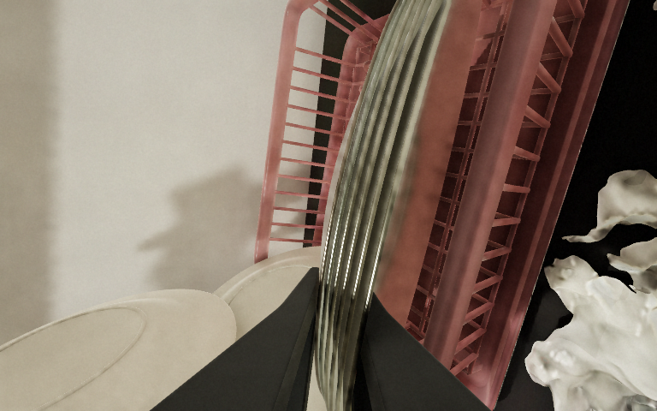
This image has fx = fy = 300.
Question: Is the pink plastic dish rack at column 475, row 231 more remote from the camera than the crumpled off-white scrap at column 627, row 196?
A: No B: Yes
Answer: A

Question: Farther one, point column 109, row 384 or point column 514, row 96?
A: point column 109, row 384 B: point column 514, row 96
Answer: A

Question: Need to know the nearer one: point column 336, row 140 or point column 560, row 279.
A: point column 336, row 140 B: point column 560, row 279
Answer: B

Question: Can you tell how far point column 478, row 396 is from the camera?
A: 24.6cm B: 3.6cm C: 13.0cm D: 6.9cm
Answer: A

